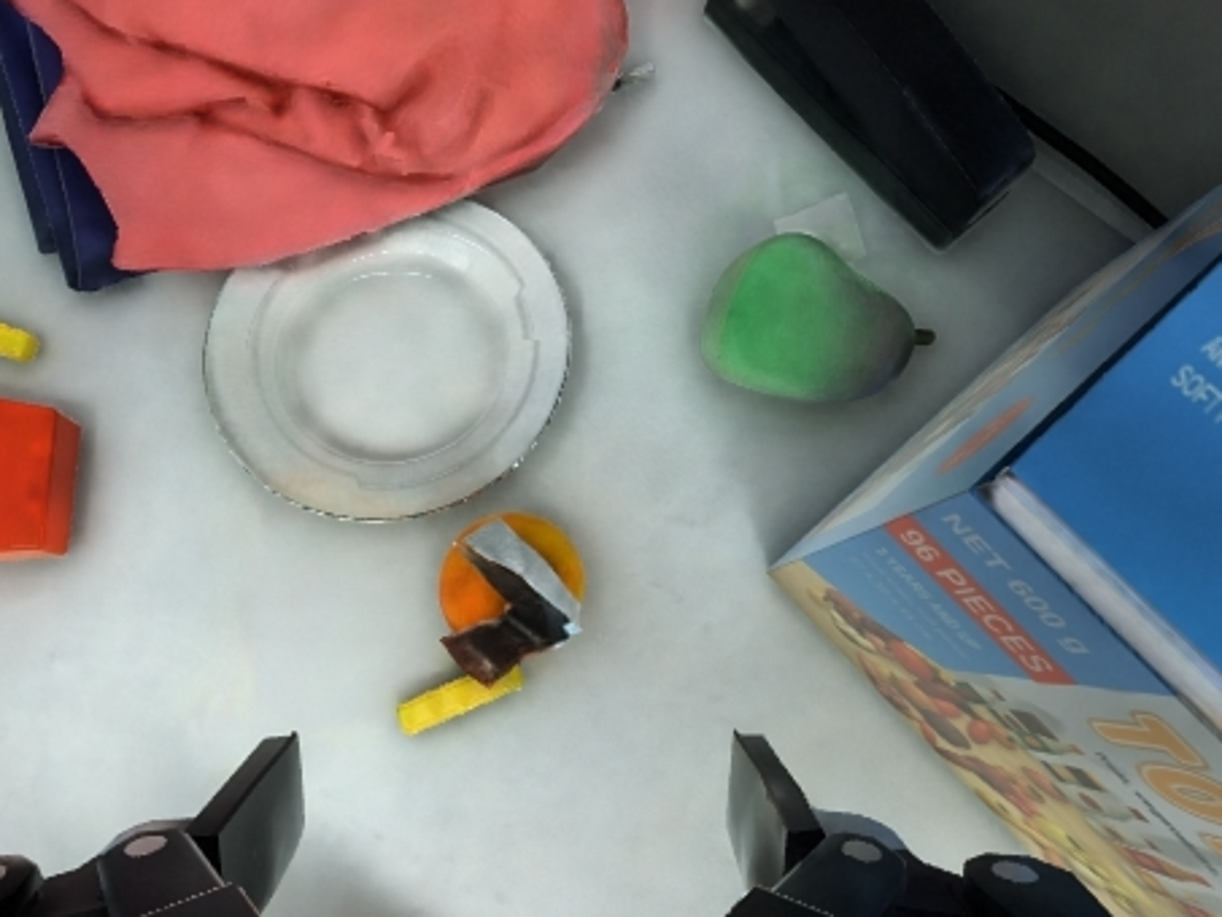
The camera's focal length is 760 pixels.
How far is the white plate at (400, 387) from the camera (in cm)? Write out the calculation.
True span ≈ 15.4 cm
Opposite edges: (215, 427), (568, 318)
Span in the image = √((568 − 215)² + (427 − 318)²) = 369 px
Distance from the camera = focal length × true span / span in the image = 760 × 15.4 / 369 = 31.7 cm
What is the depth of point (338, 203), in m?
0.33
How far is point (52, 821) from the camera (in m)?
0.31
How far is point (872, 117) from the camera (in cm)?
33.0
